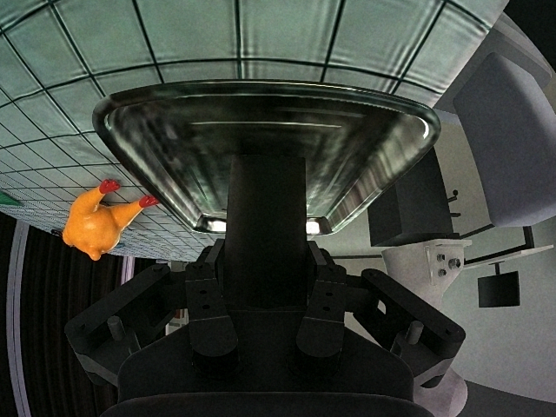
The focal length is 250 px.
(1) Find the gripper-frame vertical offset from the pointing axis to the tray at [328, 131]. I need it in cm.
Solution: Up: 7.6 centimetres.
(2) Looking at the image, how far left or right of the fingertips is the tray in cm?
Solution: Right: 3.8 centimetres.
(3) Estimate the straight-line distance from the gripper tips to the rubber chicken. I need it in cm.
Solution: Around 21.6 centimetres.
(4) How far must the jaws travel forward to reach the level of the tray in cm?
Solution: Around 0.6 centimetres.
